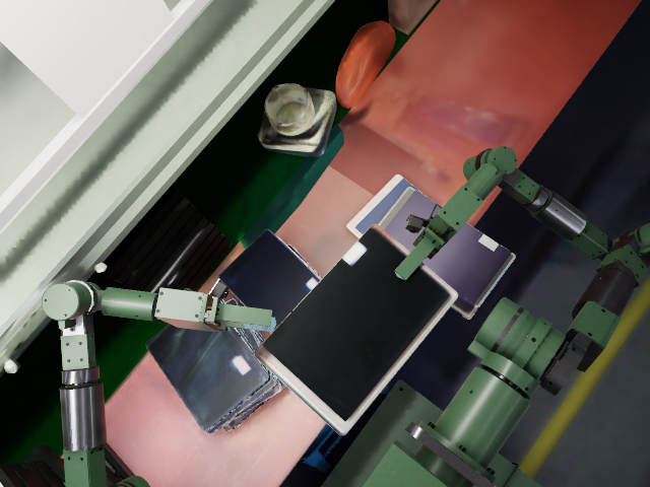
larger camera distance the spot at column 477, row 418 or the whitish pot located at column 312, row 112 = whitish pot located at column 312, row 112
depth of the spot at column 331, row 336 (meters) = 0.89
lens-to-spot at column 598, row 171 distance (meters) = 2.04
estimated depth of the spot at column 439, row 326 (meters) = 1.95
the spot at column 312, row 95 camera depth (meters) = 1.48
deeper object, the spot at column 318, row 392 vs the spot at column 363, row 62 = spot at column 363, row 62
